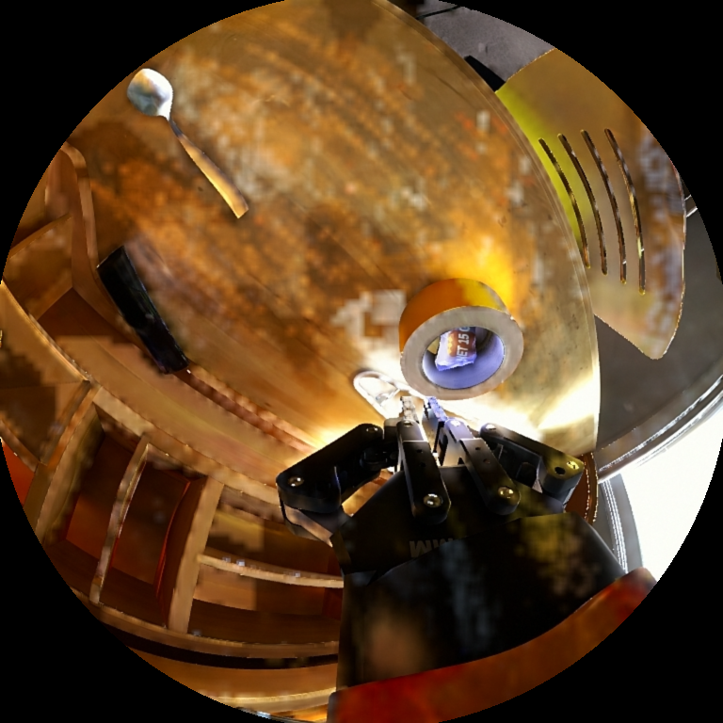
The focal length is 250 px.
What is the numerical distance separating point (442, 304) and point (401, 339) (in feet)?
0.17

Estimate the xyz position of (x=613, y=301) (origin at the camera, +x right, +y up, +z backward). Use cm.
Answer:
(39.9, 9.5, -25.4)

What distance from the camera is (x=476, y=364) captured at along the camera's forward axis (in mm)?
250

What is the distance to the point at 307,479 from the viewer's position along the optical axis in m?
0.08

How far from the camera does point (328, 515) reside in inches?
2.94

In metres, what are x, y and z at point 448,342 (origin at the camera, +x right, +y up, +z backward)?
(0.086, 0.019, -0.241)

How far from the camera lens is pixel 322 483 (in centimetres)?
8.1

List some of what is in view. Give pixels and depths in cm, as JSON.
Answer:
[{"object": "white clothes hanger", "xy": [403, 387], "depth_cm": 30.9}, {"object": "metal spoon", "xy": [216, 178], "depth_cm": 15.0}, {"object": "black elongated block", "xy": [146, 329], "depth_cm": 24.6}]

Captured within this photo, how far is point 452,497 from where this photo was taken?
7.4cm

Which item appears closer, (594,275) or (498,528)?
(498,528)

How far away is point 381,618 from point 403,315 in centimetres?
22.7

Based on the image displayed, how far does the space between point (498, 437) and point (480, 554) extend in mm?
89

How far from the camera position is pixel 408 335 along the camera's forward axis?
20.6cm

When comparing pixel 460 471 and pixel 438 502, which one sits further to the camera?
pixel 460 471

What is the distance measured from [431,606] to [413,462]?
59 mm

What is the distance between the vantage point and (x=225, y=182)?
154 millimetres

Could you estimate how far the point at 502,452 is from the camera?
4.42 inches

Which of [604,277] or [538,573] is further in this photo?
[604,277]
